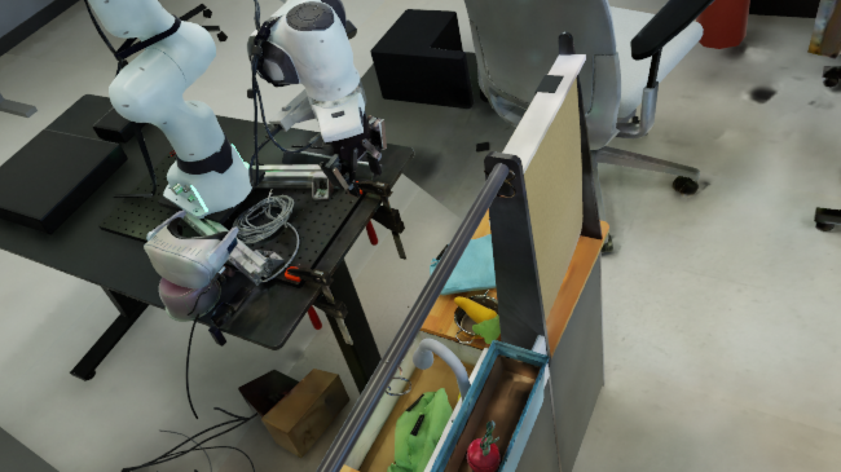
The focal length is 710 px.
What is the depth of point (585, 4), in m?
1.69
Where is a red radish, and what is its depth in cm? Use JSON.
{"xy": [481, 457], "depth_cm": 107.7}
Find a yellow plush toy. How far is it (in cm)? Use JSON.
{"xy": [491, 318], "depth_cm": 139.3}
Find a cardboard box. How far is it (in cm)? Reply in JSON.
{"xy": [295, 428], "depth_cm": 190.3}
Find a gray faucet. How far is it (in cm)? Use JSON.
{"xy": [425, 356], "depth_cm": 123.3}
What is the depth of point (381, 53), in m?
2.98
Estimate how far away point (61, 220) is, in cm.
180.2
